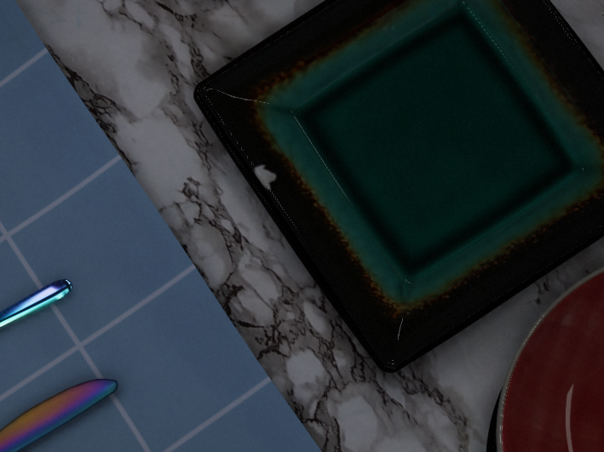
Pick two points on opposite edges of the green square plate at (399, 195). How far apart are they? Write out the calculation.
Real span ≈ 20.7 cm
Edges: (293, 231), (577, 42)
Span in the image = √((577 - 293)² + (231 - 42)²) = 341 px
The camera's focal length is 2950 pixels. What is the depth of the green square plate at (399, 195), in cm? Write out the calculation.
Distance from the camera = focal length × real span / span in the image = 2950 × 20.7 / 341 = 179.1 cm
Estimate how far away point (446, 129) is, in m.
1.791
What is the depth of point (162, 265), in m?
1.782
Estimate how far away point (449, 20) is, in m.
1.812
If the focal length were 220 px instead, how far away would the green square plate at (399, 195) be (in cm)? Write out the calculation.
Distance from the camera = focal length × real span / span in the image = 220 × 20.7 / 341 = 13.4 cm
